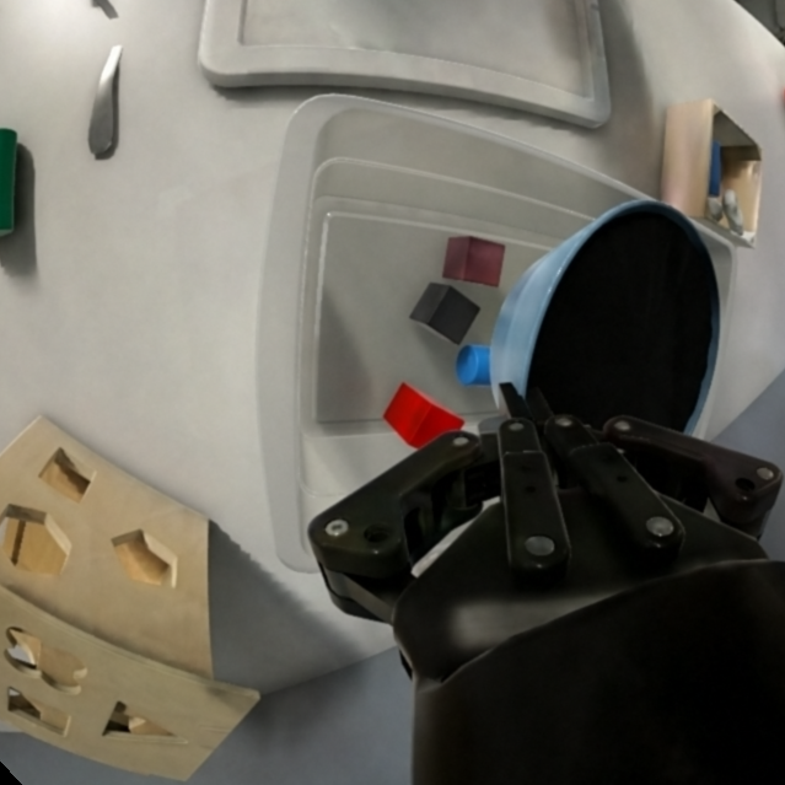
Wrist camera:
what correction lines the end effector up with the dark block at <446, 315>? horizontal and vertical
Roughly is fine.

Roughly 3 centimetres to the left and 2 centimetres up.

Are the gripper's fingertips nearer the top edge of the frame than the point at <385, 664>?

Yes.

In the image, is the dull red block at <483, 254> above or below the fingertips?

In the image, the dull red block at <483, 254> is above the fingertips.

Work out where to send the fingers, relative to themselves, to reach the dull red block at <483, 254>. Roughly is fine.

1 centimetre to the left, 6 centimetres up and 10 centimetres forward from the fingertips.

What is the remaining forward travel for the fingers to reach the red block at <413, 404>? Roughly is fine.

About 8 centimetres.

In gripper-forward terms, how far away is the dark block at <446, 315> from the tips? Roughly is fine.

Something like 9 centimetres.

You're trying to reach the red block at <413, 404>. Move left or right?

Left, as far as I can tell.

